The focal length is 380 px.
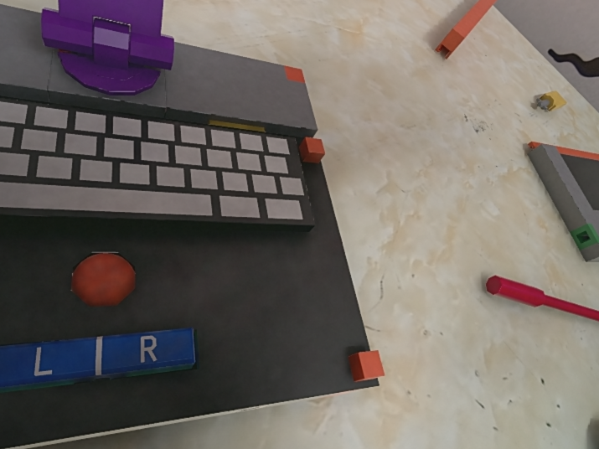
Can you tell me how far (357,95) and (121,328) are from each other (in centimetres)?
26.6

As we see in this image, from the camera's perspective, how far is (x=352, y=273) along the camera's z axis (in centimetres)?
23.3

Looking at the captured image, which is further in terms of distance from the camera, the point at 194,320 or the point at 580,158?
the point at 580,158

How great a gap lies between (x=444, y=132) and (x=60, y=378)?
337mm

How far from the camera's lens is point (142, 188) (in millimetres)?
151

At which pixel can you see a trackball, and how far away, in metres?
(97, 279), 0.128 metres

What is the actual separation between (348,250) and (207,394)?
0.439ft

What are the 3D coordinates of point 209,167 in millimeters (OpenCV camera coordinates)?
(-40, -25, 169)

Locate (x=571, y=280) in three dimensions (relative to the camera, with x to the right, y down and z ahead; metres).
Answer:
(0.219, 0.045, 0.321)

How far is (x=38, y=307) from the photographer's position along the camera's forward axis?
121mm

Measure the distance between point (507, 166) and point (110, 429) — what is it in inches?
14.72

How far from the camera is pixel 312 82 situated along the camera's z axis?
12.12 inches

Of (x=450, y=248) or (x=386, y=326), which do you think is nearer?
(x=386, y=326)

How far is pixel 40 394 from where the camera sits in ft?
0.364

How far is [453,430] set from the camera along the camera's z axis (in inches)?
8.26

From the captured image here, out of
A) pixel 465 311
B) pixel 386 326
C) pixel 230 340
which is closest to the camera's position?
pixel 230 340

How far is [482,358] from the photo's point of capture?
243 millimetres

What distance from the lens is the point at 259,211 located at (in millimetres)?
168
